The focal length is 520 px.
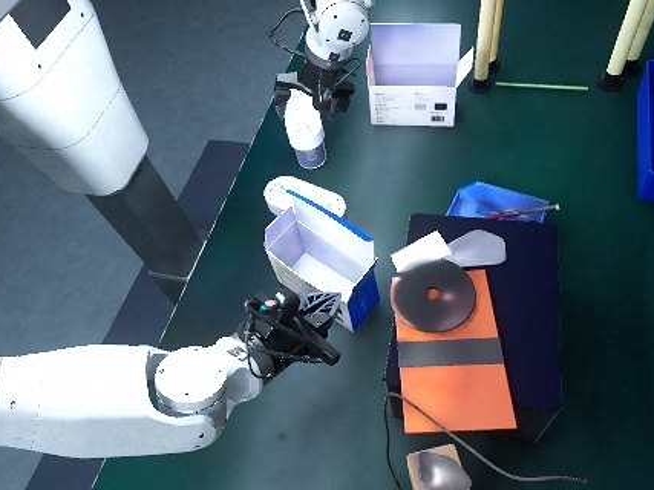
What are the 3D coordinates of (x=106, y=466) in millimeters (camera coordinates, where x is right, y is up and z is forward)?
(-339, -340, 791)

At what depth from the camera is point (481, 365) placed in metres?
0.624

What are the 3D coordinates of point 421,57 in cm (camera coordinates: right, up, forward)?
(18.9, 37.4, 102.8)

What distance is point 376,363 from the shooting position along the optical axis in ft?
2.662

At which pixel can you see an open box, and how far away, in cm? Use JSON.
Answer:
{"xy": [408, 55], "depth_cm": 103.3}

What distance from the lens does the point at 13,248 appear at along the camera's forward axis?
2121 mm

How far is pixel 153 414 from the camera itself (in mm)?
516

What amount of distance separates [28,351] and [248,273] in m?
1.322

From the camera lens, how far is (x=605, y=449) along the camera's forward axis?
27.33 inches

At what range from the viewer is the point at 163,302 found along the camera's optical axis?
1847mm

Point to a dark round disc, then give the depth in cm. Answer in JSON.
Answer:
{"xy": [418, 316], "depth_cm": 66.6}

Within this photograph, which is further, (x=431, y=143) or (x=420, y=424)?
(x=431, y=143)

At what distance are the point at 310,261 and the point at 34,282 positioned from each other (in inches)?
60.80

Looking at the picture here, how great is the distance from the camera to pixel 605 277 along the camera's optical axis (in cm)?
82.8

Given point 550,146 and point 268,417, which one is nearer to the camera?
point 268,417

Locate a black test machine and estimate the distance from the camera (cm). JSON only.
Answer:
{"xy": [530, 323], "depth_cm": 64.8}

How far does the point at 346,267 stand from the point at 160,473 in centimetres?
42.7

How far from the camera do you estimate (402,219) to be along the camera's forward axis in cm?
95.5

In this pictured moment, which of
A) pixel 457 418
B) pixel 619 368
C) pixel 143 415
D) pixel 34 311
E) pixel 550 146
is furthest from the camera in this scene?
pixel 34 311

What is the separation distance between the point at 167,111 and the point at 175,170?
1.338 ft
